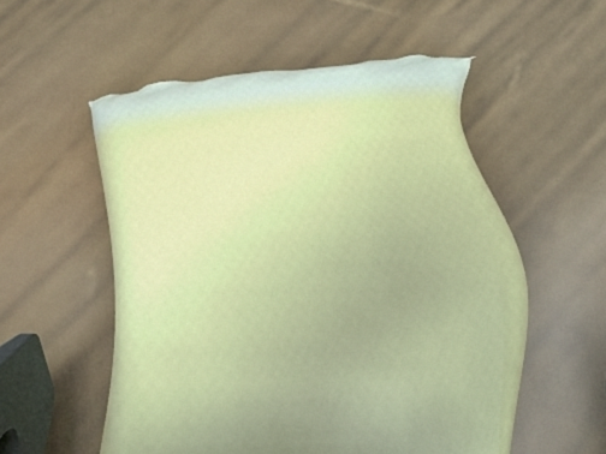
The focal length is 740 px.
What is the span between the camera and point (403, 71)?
145 mm

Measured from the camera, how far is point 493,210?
5.21 inches

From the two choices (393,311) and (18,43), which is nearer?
(393,311)

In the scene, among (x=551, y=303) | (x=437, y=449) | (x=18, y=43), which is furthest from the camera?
(x=18, y=43)

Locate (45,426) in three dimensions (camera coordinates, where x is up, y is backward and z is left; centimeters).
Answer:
(-3.2, -11.6, 4.1)

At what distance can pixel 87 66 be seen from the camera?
6.36 inches

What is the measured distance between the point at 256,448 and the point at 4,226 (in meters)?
0.072

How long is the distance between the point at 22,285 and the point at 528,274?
100 millimetres

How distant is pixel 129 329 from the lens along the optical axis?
125mm

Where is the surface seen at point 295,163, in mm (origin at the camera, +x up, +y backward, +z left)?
(12, -135, 1)

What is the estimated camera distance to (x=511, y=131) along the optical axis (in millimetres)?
155

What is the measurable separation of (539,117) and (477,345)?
0.057 m

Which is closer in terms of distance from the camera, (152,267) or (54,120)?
(152,267)

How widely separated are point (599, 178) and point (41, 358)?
0.366 feet

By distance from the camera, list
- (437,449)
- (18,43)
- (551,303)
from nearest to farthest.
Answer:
(437,449), (551,303), (18,43)

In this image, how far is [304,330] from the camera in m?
0.124

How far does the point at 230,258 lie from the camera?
12.8cm

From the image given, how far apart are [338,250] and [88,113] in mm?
67

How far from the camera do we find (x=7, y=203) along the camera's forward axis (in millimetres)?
151

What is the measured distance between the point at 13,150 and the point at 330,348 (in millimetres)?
82

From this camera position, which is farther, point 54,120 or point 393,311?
point 54,120

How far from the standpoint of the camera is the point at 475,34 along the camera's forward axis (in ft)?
0.533

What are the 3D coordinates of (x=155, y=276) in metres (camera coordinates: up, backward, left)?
(-0.009, -0.127, 0.026)
